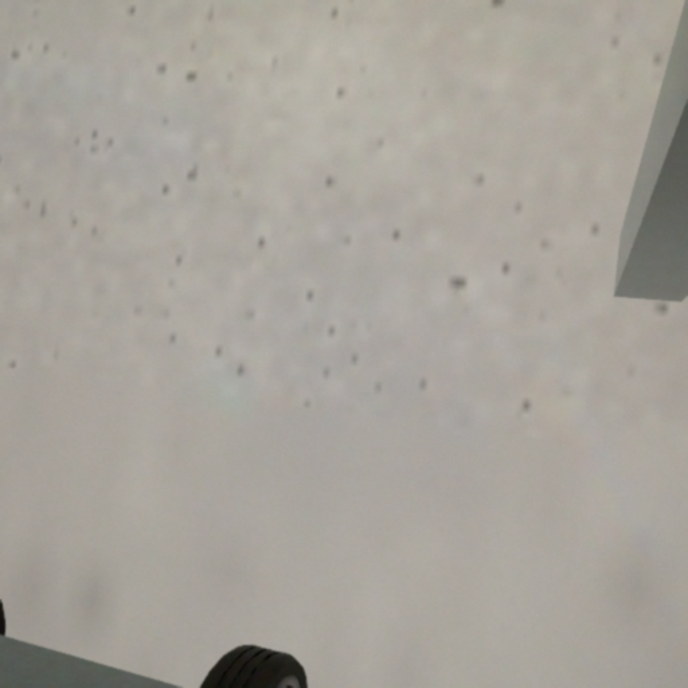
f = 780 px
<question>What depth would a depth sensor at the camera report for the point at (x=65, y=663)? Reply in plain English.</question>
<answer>The depth is 473 mm.</answer>
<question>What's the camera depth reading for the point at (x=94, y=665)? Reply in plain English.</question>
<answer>It's 475 mm away.</answer>
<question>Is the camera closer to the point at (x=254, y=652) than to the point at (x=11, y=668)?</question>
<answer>No</answer>
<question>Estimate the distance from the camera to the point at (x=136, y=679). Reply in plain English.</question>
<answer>Close to 465 mm.</answer>
